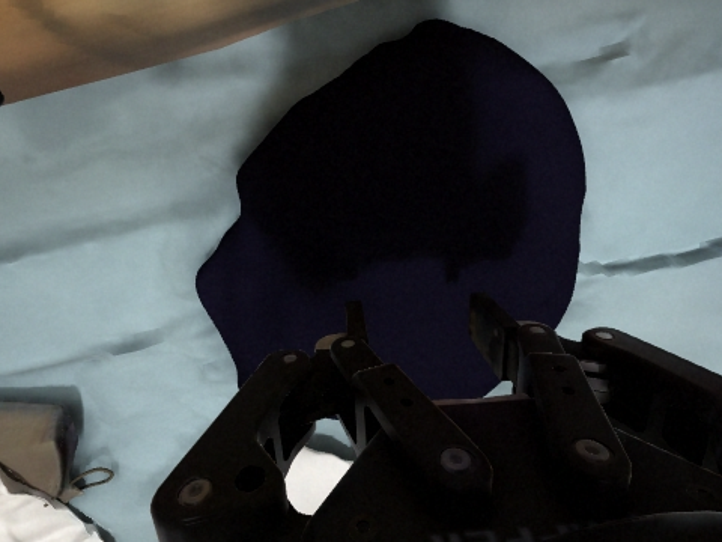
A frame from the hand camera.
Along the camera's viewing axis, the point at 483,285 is 20 cm out.
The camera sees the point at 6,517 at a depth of 33 cm.
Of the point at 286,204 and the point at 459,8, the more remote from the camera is the point at 459,8.
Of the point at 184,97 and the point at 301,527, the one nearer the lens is the point at 301,527.
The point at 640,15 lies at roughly 25 cm from the camera.
